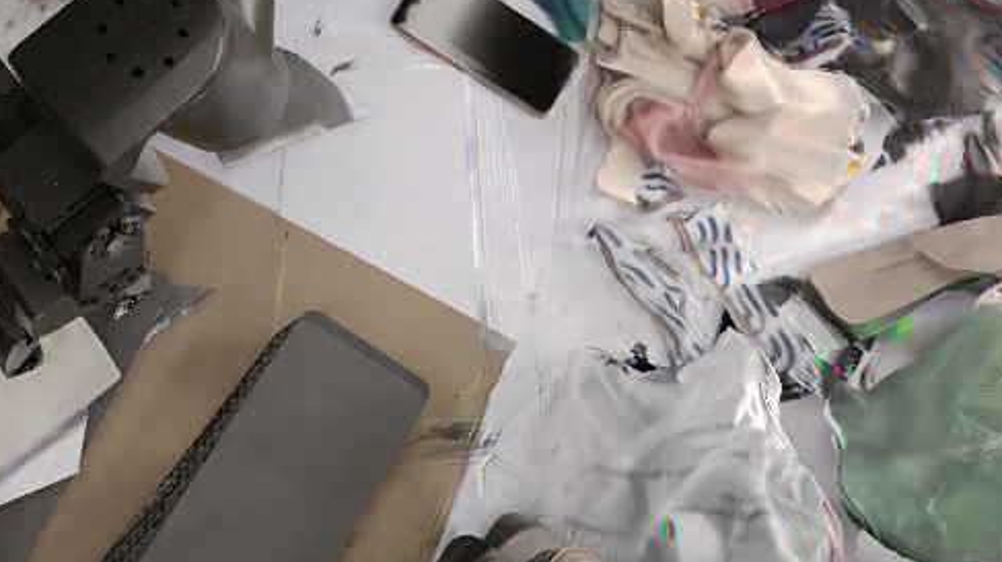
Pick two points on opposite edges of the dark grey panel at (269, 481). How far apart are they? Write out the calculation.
Actual size ≈ 11.3 cm
Endpoints: (215, 446), (349, 533)
Size in pixels = √((349 - 215)² + (533 - 446)²) = 160 px
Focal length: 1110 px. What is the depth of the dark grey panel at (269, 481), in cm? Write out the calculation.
Depth = focal length × actual size / size in pixels = 1110 × 11.3 / 160 = 78.4 cm
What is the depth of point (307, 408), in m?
0.806
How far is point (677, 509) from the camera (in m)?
0.841
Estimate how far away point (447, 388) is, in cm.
89.5
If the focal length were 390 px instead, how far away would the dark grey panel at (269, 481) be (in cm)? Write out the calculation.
Depth = focal length × actual size / size in pixels = 390 × 11.3 / 160 = 27.5 cm
